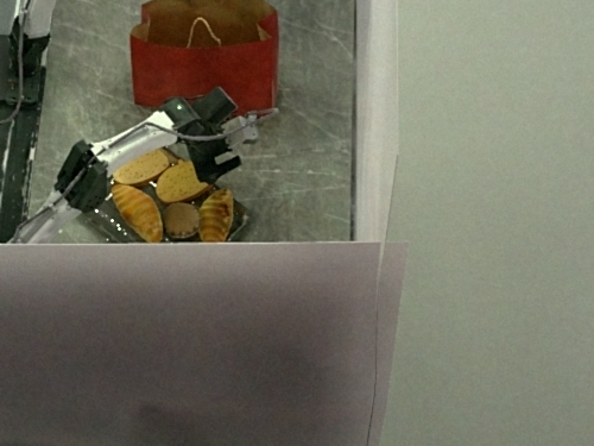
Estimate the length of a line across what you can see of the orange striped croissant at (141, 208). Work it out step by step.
Actual size ≈ 7.5 cm
Endpoints: (127, 223), (151, 198)
Apparent size = √((151 − 127)² + (223 − 198)²) = 35 px
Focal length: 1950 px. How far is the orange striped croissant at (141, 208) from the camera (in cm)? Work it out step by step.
Distance = focal length × actual size ÷ apparent size = 1950 × 7.5 ÷ 35 = 417.9 cm
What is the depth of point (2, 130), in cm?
438.1
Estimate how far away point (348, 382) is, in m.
3.667
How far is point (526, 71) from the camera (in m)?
5.490
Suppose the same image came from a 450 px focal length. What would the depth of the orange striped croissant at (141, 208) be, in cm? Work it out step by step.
Distance = focal length × actual size ÷ apparent size = 450 × 7.5 ÷ 35 = 96.4 cm
